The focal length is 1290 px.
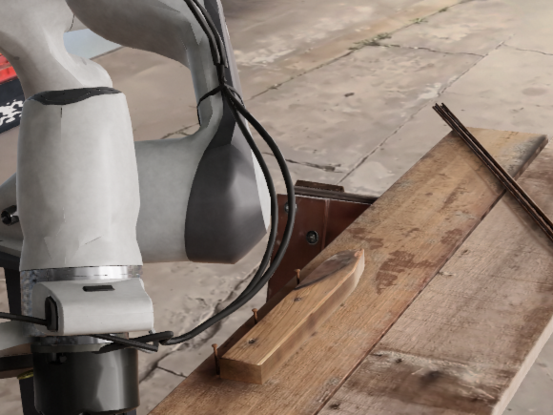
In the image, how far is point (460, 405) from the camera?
1.267m

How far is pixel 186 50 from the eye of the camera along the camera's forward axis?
1.048 metres

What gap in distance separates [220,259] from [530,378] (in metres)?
1.888

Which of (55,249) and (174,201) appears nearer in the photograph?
(55,249)

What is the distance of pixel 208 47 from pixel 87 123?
17.9 cm

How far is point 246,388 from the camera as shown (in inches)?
51.73

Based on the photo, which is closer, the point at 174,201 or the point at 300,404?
the point at 174,201

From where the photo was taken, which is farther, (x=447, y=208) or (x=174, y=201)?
(x=447, y=208)

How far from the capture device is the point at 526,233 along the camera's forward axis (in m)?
1.655

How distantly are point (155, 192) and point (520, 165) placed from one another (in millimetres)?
1029

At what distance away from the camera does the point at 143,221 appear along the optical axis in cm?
95.8

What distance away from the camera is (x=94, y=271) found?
876 mm

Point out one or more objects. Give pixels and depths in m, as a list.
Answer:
- wooden block (316,299): 1.448 m

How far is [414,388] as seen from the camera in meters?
1.301

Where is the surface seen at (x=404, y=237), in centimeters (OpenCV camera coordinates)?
(16.2, 3.8, 166.2)

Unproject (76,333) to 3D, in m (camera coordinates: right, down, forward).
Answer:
(-0.130, 0.082, 0.830)

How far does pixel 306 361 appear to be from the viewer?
1364mm

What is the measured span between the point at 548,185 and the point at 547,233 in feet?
0.592
